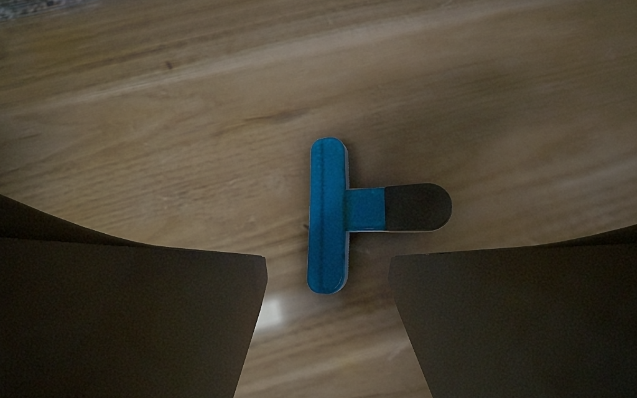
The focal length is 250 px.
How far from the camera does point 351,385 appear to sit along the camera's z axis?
0.391 ft

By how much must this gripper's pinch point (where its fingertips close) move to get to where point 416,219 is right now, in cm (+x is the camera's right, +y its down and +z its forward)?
(3.8, -1.7, 1.0)

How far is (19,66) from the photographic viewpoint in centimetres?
15.1

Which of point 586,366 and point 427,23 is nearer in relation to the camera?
point 586,366

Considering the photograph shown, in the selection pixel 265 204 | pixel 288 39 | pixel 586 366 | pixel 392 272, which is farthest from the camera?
pixel 288 39

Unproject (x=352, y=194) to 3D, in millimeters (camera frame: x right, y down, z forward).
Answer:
(16, -2, 119)

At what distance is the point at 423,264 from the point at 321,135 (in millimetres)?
99

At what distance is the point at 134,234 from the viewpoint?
0.132m

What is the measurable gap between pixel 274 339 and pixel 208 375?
0.268ft

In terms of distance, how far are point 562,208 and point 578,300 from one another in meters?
0.152

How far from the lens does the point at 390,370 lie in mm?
121

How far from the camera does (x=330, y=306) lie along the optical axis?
0.126 m

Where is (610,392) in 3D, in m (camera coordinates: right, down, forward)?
(0.030, 0.020, 0.025)

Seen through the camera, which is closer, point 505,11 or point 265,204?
point 265,204

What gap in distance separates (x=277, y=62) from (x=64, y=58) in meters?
0.131

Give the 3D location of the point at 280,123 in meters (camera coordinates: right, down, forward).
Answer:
(-0.022, -0.045, 0.145)

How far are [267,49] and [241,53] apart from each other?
0.016m

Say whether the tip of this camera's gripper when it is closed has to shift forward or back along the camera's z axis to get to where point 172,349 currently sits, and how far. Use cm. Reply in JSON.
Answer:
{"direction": "back", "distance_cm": 5.8}

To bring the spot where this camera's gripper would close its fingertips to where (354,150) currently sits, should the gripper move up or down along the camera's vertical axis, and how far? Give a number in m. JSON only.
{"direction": "up", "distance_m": 0.054}

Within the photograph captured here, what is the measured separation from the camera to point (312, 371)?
0.120 m

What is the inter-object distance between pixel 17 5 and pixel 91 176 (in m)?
0.133

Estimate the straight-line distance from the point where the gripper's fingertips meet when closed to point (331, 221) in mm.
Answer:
29

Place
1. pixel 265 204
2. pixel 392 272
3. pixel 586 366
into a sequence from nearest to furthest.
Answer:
pixel 586 366, pixel 392 272, pixel 265 204

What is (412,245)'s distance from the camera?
132 mm

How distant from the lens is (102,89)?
5.84 inches

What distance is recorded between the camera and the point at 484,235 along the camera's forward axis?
13.4cm
